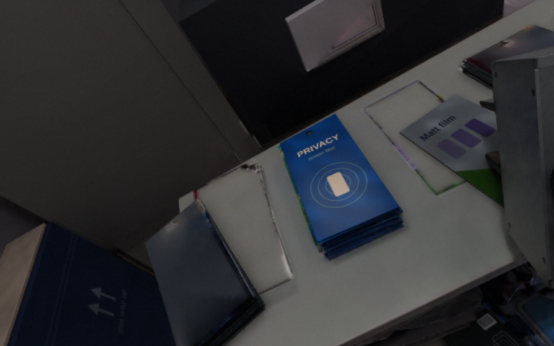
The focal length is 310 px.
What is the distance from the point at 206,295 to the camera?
362 millimetres

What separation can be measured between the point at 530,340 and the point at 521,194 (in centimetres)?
40.3

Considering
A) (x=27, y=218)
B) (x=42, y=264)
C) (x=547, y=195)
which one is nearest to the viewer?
(x=547, y=195)

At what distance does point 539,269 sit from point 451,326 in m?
0.358

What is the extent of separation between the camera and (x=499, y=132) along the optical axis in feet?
0.824

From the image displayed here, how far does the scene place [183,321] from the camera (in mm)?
354

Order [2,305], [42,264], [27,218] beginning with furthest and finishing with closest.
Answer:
1. [27,218]
2. [42,264]
3. [2,305]

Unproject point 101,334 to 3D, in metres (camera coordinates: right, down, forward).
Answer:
(-0.679, 0.623, 1.195)

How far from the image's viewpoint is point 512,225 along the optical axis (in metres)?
0.257

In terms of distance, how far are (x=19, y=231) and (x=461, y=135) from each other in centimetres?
167.5

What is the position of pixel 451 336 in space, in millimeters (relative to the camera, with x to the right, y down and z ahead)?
(284, 267, 505)

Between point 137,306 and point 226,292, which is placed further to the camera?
point 137,306

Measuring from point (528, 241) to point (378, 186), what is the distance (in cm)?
15.2

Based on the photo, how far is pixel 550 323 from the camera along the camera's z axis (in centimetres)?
44.8

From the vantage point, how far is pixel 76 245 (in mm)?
1298

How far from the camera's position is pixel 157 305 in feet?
5.191

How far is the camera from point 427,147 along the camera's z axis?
1.266ft

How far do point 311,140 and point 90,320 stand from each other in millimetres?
1221

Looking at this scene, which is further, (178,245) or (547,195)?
(178,245)

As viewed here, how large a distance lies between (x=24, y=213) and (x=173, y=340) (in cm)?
92.2

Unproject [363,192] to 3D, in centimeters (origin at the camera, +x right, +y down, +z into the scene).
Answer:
(10.1, 2.3, 36.1)

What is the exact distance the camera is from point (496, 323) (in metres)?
0.491

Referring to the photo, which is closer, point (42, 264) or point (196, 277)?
point (196, 277)
